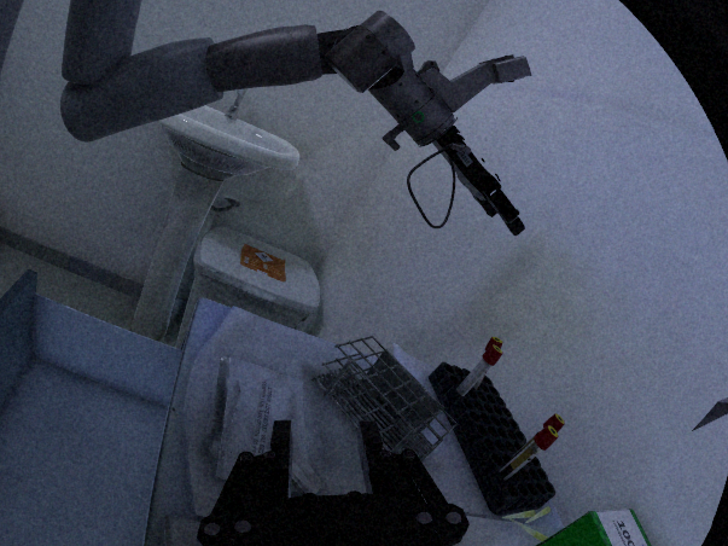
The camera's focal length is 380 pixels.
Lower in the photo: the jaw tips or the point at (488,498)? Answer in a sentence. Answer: In the photo, the point at (488,498) appears lower than the jaw tips.
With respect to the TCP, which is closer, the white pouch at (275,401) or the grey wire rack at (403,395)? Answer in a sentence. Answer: Checking the white pouch at (275,401) against the grey wire rack at (403,395), the one nearer my gripper is the white pouch.
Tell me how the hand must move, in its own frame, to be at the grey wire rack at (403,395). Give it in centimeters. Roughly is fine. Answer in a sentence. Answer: The gripper should go 8 cm right, 6 cm down and 13 cm forward.
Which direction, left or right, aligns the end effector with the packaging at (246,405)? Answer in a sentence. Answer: To bring the tool in line with the packaging at (246,405), nudge it left.
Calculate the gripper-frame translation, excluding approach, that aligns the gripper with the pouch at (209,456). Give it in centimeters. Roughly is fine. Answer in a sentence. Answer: The end effector points straight at the pouch at (209,456) after shifting 7 cm left and 4 cm down.
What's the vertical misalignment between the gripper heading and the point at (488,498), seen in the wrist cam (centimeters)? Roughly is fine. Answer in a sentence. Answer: In end-effector coordinates, the vertical delta from the gripper's pointing axis to the point at (488,498) is 14 cm down.
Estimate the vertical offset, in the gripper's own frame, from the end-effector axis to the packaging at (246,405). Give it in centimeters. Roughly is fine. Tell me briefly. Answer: Shift 3 cm down.
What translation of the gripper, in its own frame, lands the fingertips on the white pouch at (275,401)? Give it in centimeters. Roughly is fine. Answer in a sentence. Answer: It's 3 cm left, 4 cm down and 8 cm forward in the gripper's frame.
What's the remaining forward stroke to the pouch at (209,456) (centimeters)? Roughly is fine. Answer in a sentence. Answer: The approach-axis offset between the TCP and the pouch at (209,456) is 2 cm.
